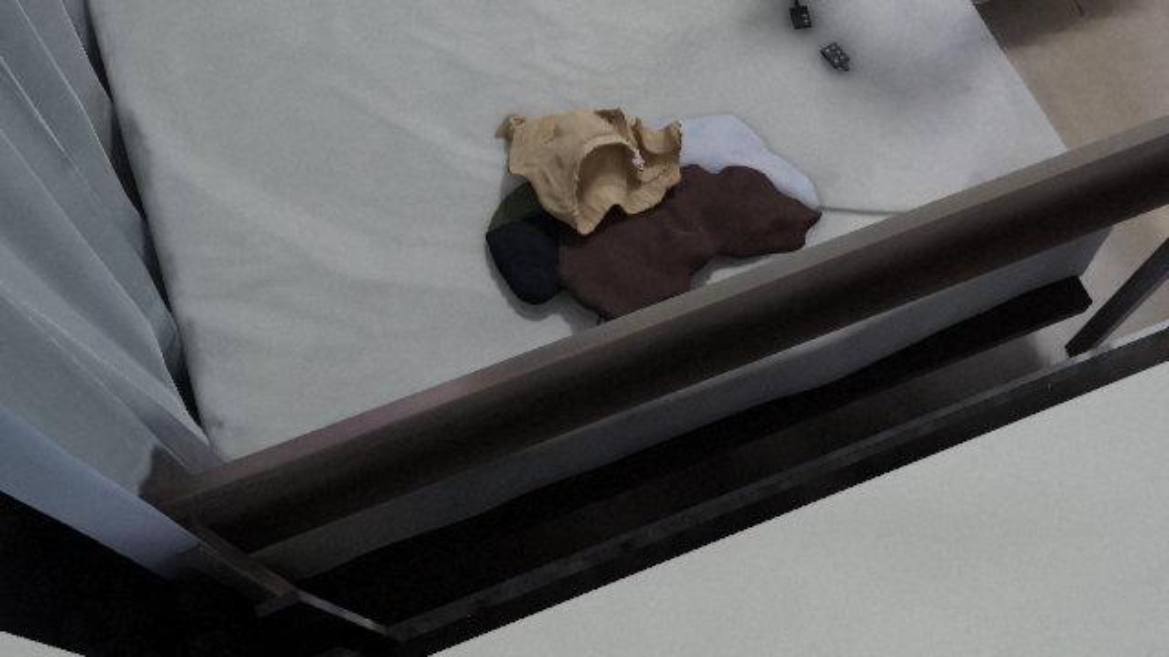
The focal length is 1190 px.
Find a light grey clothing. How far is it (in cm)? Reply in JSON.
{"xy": [709, 148], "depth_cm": 193.9}
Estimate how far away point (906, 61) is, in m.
2.050
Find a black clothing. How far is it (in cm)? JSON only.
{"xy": [534, 250], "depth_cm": 185.9}
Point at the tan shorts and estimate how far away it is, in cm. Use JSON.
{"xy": [559, 156], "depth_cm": 183.1}
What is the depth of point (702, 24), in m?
2.082
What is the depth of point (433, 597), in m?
2.129
